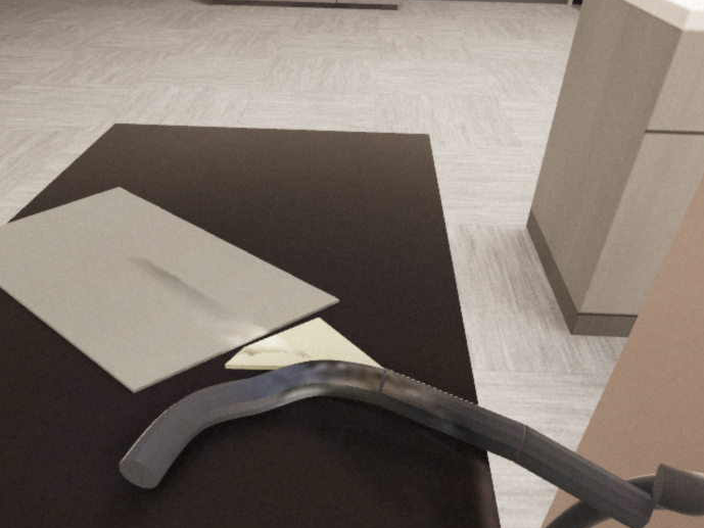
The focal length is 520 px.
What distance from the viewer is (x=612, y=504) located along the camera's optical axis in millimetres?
148

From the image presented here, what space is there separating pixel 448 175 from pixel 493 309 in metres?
0.61

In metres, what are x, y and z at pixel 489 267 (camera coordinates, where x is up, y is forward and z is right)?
(-0.007, 1.207, 0.323)

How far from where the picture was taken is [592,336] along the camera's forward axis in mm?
1029

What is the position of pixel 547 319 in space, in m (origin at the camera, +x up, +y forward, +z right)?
(-0.114, 1.067, 0.404)

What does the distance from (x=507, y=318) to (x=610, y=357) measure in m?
0.20

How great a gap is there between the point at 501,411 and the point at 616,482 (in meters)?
0.78

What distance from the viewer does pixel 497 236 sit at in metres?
1.31

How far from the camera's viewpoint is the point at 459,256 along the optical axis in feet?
4.06

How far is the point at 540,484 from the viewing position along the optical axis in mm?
779

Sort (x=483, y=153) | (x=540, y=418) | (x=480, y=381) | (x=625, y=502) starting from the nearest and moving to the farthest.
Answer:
(x=625, y=502), (x=540, y=418), (x=480, y=381), (x=483, y=153)

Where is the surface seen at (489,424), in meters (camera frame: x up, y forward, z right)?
(-0.047, 0.152, 0.040)

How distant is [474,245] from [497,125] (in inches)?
31.99

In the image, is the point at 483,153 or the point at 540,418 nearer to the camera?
the point at 540,418

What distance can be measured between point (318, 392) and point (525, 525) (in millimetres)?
701

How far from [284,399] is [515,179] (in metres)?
1.52

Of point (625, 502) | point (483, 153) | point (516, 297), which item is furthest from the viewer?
point (483, 153)

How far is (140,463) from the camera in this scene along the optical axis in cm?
13.7

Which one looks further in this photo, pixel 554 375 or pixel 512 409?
pixel 554 375

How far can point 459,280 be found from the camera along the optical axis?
3.824ft

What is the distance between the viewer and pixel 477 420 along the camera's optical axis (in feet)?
0.50

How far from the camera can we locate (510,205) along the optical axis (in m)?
1.43
